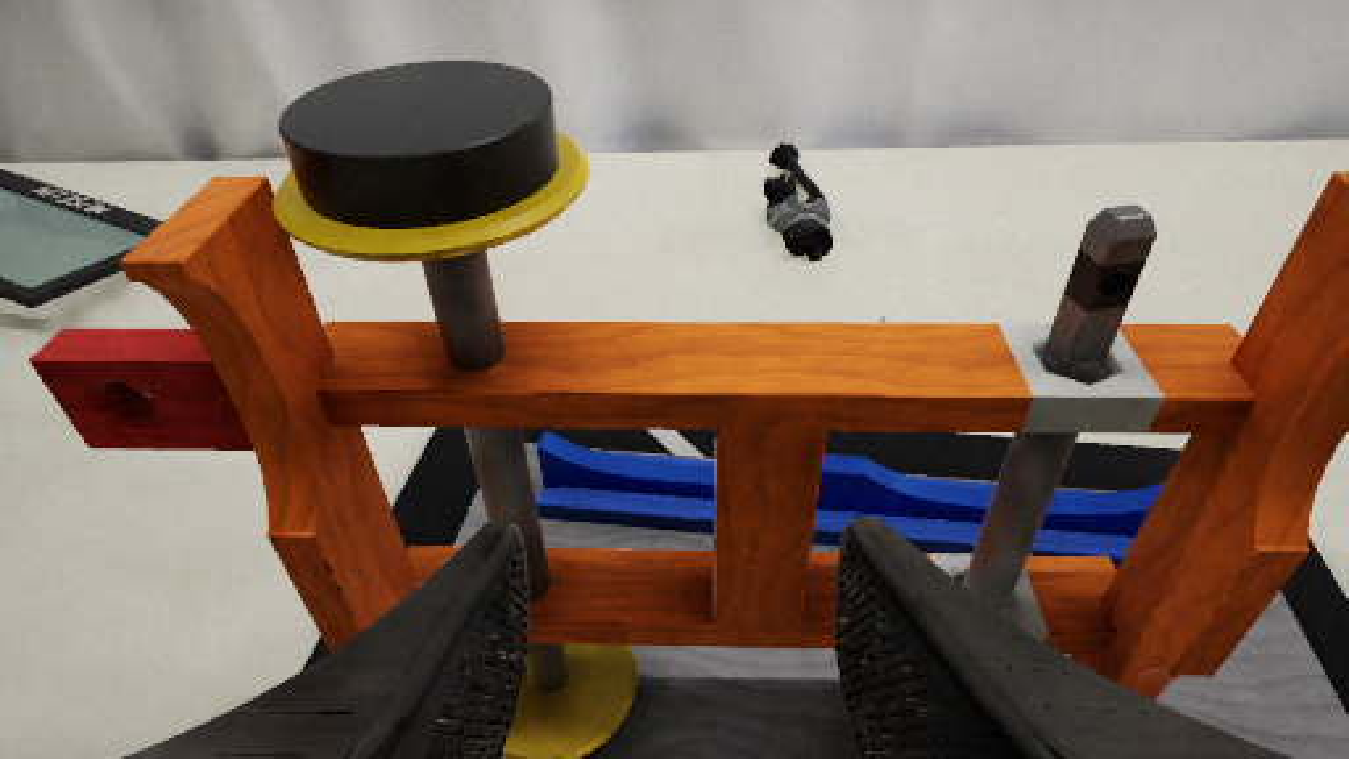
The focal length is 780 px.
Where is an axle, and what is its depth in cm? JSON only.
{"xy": [1115, 227], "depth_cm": 11.2}
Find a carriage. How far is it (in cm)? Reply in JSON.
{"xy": [1279, 412], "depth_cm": 11.6}
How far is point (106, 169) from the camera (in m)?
0.52
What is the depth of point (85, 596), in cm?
25.4
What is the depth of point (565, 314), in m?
0.37
